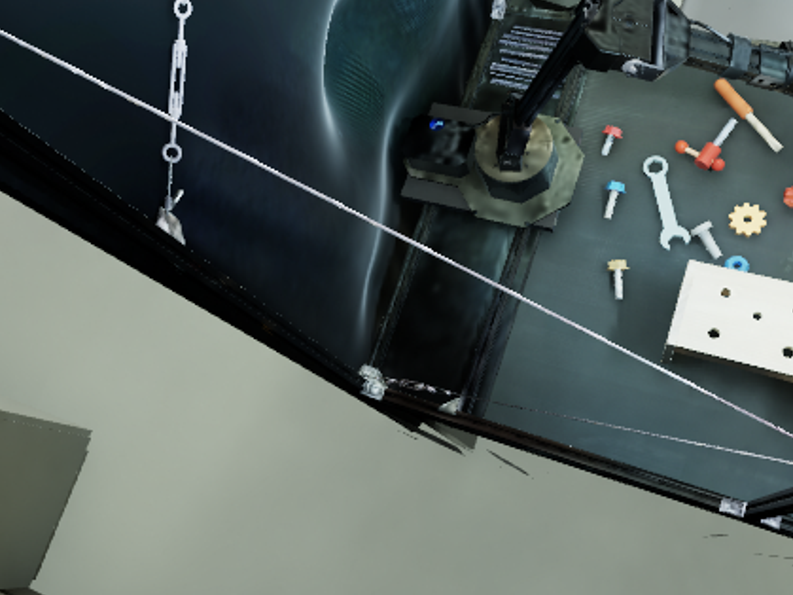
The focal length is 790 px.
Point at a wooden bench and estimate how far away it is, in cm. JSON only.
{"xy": [693, 307], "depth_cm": 110.6}
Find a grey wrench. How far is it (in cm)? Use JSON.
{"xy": [676, 232], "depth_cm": 126.0}
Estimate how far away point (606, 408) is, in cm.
122.2
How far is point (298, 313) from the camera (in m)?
1.037
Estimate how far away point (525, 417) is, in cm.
125.1
